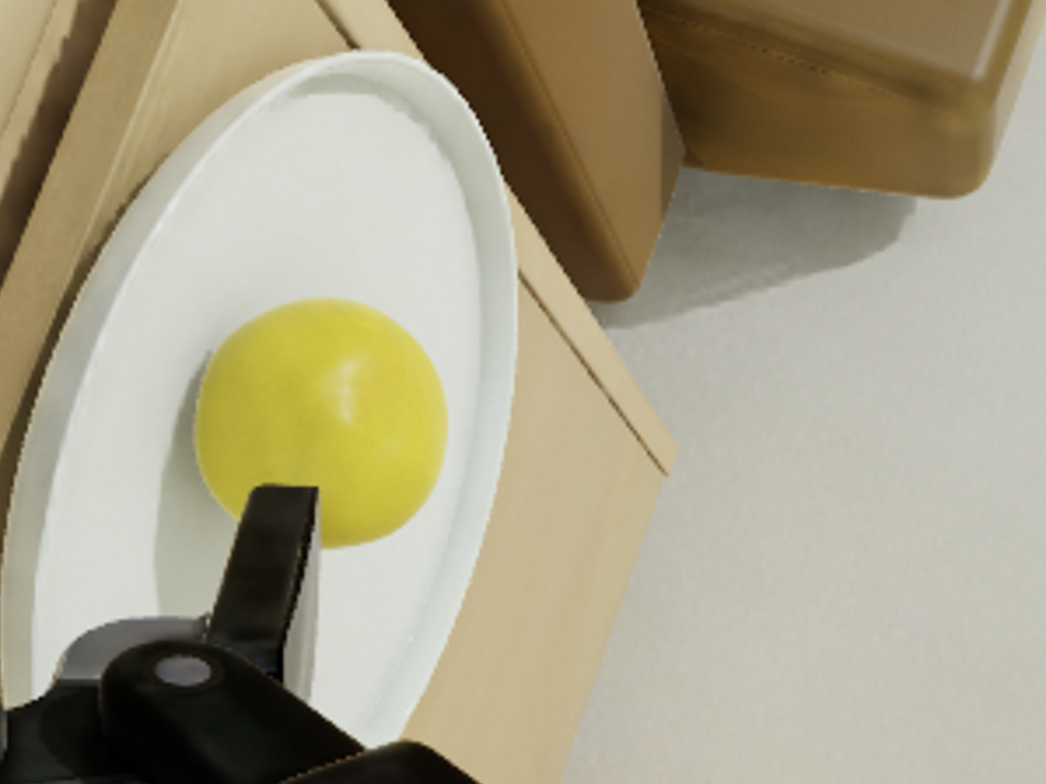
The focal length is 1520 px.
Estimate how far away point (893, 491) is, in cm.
87.6
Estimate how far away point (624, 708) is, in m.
0.90
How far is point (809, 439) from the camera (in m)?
0.90
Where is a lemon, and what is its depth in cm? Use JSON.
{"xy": [271, 390], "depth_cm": 38.2}
